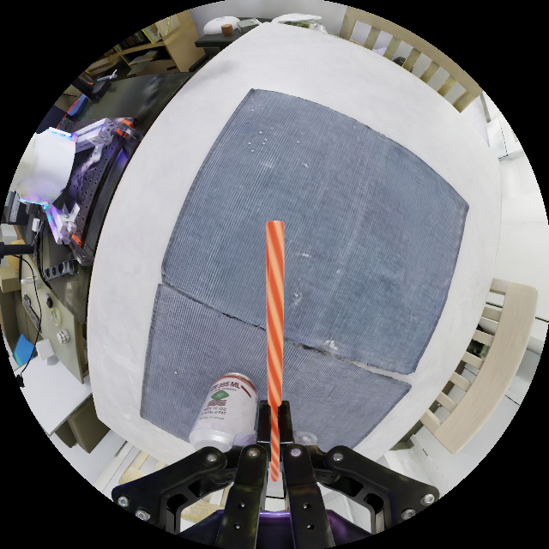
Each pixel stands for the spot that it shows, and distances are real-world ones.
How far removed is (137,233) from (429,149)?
1.648ft

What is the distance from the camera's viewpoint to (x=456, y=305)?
0.236 metres

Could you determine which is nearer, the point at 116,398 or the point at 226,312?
the point at 226,312

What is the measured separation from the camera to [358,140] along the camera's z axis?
0.210 meters

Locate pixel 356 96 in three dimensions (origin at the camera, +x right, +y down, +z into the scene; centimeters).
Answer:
(13.8, -29.9, 20.2)

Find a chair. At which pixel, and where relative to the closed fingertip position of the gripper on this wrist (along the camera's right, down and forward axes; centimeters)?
[432, 419], offset (40.2, 28.1, 16.0)

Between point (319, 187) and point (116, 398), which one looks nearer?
point (319, 187)

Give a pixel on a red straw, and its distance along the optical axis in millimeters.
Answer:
(273,362), 93 millimeters

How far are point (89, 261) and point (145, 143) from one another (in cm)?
22.5

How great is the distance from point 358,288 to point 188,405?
0.331 metres

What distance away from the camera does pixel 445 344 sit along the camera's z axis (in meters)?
0.244

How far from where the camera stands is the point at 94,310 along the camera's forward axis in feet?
0.796

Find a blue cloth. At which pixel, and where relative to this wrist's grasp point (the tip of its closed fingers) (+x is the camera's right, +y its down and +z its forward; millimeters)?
(331,179), offset (73, -210, 113)

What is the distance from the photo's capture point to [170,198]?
8.81 inches

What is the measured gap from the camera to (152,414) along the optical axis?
0.856 feet

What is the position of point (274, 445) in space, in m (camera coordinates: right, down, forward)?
(0.000, 0.124, 0.100)

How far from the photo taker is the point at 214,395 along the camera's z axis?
187mm

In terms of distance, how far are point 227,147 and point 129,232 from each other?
0.192 m

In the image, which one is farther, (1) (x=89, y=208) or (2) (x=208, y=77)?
(1) (x=89, y=208)

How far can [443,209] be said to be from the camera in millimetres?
218
